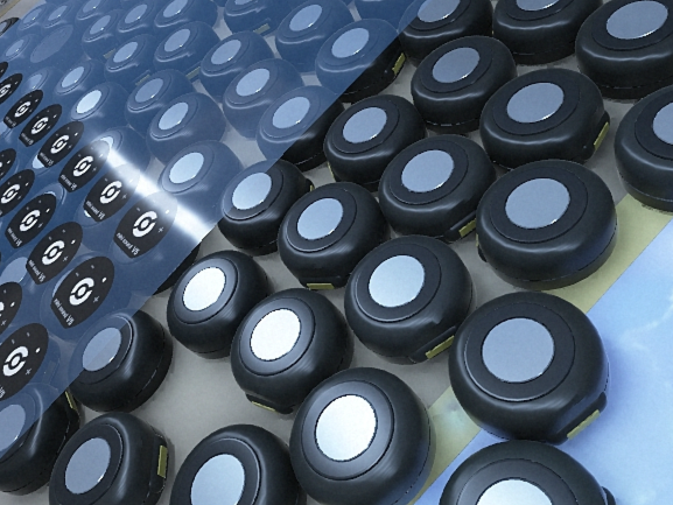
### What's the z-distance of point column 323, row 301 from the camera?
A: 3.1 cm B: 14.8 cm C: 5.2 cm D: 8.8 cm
B: 14.8 cm

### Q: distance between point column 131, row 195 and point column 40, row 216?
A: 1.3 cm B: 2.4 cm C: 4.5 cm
C: 4.5 cm

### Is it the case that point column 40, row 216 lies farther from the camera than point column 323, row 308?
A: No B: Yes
B: Yes

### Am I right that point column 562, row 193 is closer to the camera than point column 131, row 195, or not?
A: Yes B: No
A: Yes

